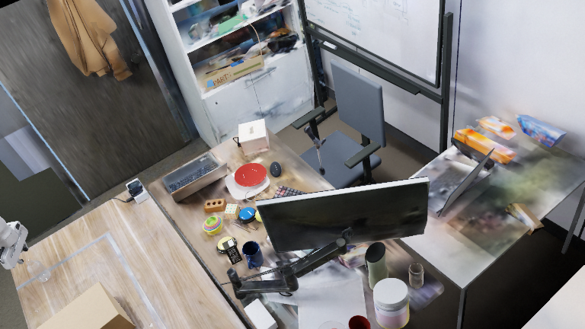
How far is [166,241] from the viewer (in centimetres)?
223.7

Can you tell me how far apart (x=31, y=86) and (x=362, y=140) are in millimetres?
2168

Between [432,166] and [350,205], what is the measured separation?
0.911 metres

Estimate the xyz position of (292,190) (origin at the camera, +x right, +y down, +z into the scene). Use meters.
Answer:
(0.002, 0.130, 2.350)

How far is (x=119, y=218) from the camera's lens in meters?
2.407

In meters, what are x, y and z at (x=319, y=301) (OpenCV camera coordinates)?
(0.109, 0.557, 1.920)

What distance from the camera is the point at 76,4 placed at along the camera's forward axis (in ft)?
9.447

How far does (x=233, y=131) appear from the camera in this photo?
372.8 cm

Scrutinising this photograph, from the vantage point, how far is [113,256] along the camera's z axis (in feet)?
7.339

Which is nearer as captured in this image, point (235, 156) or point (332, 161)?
point (235, 156)

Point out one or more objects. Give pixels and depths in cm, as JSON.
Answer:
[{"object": "wipes canister", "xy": [397, 295], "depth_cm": 166.1}, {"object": "white box", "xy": [250, 138], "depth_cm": 254.4}, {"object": "monitor", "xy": [340, 209], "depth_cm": 170.9}, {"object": "red bowl", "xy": [246, 179], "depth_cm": 248.7}, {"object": "clear bottle", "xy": [39, 273], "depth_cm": 215.7}, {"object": "laptop", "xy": [185, 181], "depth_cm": 256.1}]

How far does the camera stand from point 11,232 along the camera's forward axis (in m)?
1.994

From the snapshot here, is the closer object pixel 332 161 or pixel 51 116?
pixel 332 161

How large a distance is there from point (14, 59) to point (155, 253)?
1.674 m

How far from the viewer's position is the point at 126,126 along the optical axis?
3.642 metres

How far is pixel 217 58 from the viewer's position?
3419 millimetres

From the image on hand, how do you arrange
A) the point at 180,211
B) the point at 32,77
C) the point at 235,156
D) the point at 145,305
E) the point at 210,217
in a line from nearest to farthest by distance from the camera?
the point at 145,305, the point at 210,217, the point at 180,211, the point at 235,156, the point at 32,77

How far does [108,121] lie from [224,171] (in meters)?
1.508
